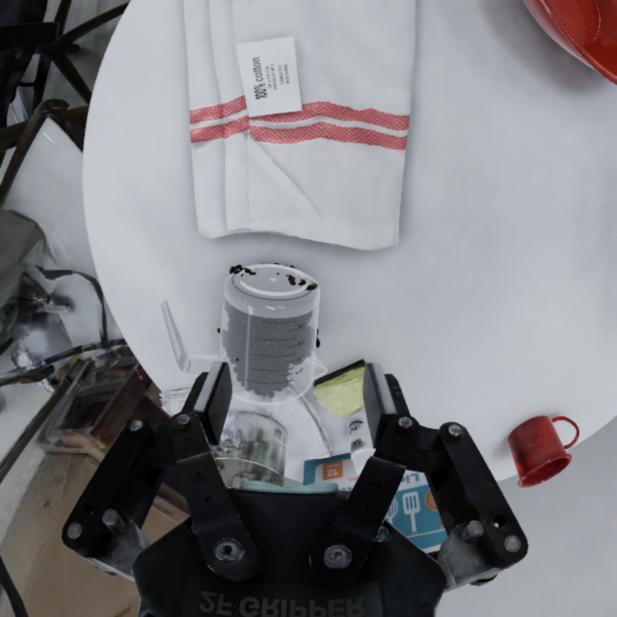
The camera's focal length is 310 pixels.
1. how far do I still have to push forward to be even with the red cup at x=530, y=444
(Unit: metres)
0.082 m
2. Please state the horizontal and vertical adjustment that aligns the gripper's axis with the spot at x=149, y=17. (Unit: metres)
0.110 m left, 0.227 m up
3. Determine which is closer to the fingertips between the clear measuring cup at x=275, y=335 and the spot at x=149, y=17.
the clear measuring cup at x=275, y=335
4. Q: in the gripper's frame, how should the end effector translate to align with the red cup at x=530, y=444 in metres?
0.317 m right, 0.220 m down
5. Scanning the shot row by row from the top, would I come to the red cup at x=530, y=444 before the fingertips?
no
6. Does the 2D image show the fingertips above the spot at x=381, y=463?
yes
